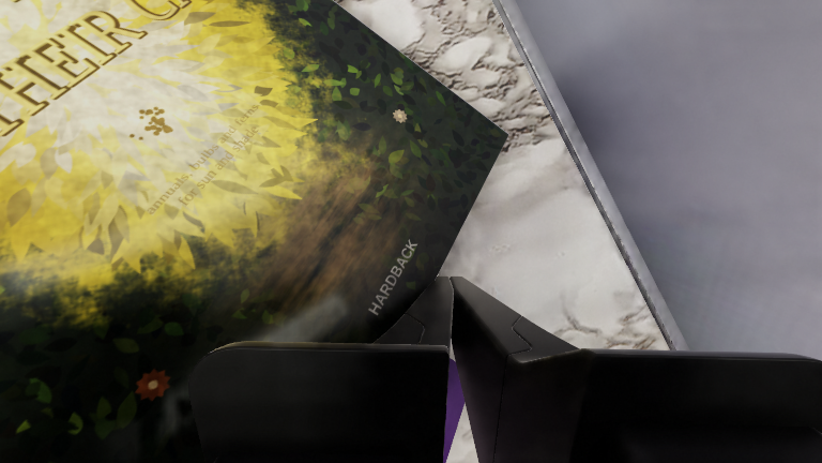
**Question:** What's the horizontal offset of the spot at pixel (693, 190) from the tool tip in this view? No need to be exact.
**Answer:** right: 0.12 metres

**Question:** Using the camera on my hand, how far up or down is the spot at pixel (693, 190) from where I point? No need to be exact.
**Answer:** up: 0.02 metres

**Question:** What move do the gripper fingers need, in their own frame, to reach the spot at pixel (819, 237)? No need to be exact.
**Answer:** right: 0.14 metres, up: 0.01 metres, forward: 0.02 metres

